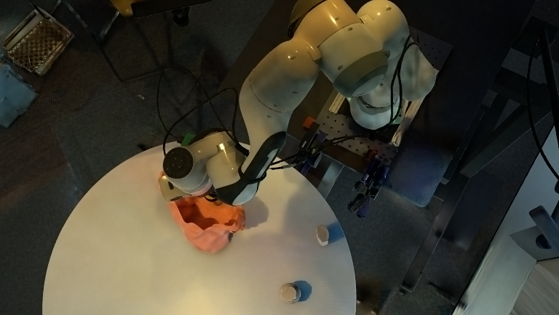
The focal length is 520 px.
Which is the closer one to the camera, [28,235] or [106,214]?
[106,214]

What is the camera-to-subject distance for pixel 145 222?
5.082 ft

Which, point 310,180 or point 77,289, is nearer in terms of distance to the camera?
point 77,289

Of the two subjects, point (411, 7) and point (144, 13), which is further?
point (411, 7)

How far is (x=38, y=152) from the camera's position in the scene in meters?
2.783

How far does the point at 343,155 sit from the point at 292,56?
70.3cm

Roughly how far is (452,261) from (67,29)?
2.402 meters

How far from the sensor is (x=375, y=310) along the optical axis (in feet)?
8.002

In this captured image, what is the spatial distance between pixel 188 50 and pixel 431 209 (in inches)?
60.80

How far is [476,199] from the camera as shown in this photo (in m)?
2.532

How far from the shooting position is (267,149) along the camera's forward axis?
1.028m

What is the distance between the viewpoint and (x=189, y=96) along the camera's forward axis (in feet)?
9.181

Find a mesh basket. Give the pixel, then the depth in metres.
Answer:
[34,41], 2.839 metres

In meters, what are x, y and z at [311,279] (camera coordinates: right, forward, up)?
(0.092, 1.472, -0.346)

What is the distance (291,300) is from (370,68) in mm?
720

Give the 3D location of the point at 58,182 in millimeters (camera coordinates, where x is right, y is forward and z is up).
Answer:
(-1164, 2730, -132)

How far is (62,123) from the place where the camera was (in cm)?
281.7

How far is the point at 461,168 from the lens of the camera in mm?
2430
